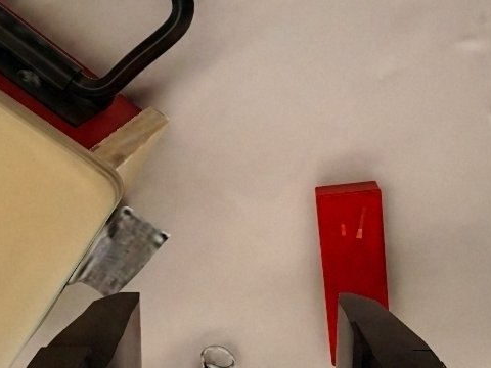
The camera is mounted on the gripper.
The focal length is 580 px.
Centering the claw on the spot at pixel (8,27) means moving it 8cm to the left and 8cm up.
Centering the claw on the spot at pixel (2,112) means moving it 7cm to the left and 6cm up.
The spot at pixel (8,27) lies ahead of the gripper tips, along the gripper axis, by 7cm.
